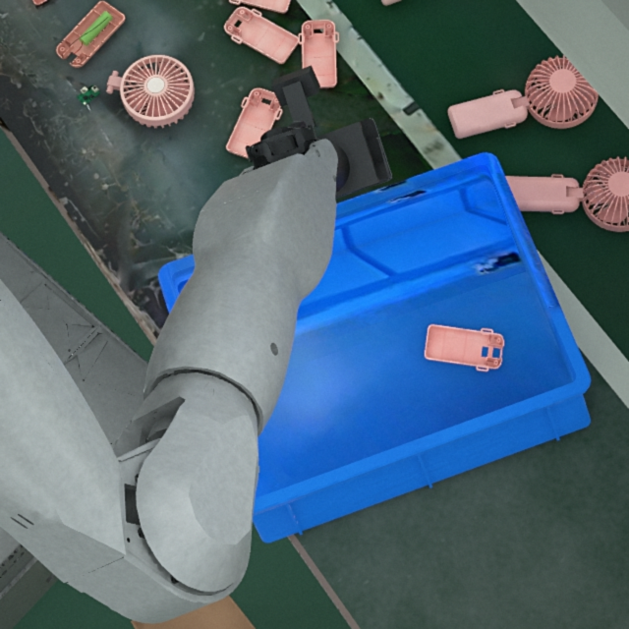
Find the depth of the pink fan at (535, 198). Answer: Approximately 155 cm
Tell me how far into the scene the pink cover at (449, 339) sits, measured from the camera. Answer: Approximately 150 cm
How far away does the surface at (565, 389) sit from the point where this was shot? Answer: Approximately 139 cm
Quick one: depth of the surface at (592, 220)? Answer: Approximately 156 cm
What is the direct line distance between the surface at (57, 285) and the pink cover at (449, 339)? Answer: Approximately 80 cm
So how far away from us is the surface at (57, 285) in this picture? Answer: Approximately 206 cm
Say which is nearer to the lens: the surface at (418, 84) or the surface at (120, 607). Answer: The surface at (120, 607)
Give me the direct distance from the pink fan at (535, 198) to the surface at (418, 84). Answer: Approximately 22 cm
